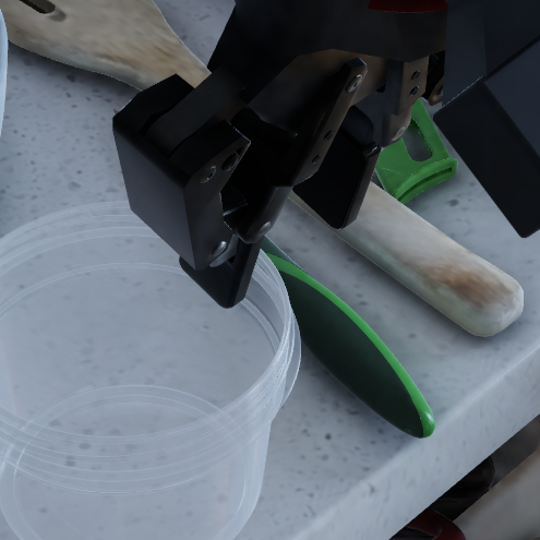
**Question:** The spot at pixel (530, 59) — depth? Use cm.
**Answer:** 55.4

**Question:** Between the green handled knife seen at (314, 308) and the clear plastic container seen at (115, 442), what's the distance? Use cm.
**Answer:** 14.4

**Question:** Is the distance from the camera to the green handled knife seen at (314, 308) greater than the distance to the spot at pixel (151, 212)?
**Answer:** yes

